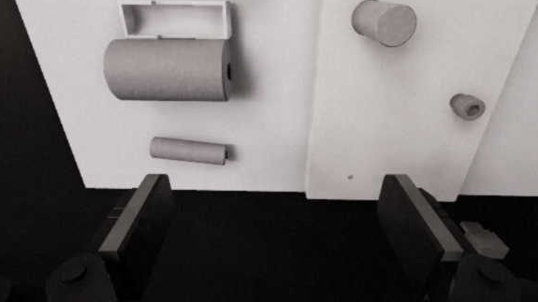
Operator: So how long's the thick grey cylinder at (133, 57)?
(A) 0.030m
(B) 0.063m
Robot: (B)
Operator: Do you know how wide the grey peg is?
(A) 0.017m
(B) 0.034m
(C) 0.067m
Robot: (A)
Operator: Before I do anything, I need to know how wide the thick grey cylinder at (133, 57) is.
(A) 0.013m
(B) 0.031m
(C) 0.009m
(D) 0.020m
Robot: (B)
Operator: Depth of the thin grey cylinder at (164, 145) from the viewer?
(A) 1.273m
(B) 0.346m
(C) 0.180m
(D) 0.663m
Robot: (C)
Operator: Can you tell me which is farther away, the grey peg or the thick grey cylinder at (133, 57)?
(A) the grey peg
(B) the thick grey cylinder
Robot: (B)
